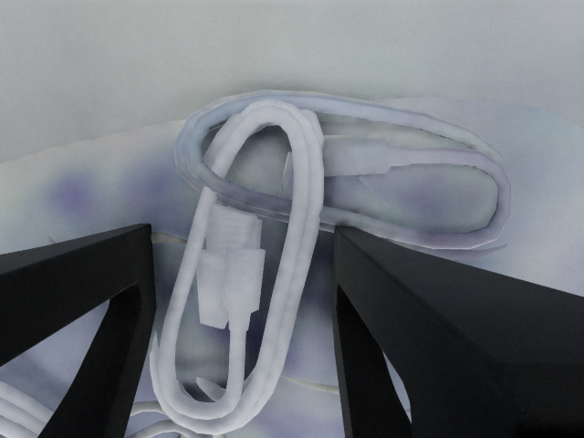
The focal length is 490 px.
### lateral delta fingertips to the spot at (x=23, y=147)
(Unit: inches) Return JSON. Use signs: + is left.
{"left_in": 1.9}

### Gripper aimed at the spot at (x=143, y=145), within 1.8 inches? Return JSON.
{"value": true}

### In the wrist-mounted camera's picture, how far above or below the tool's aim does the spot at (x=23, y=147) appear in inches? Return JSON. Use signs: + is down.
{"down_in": -0.8}

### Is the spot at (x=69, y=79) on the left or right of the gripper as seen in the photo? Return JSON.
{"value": "left"}

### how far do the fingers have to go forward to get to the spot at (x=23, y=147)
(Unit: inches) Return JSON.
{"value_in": 0.5}

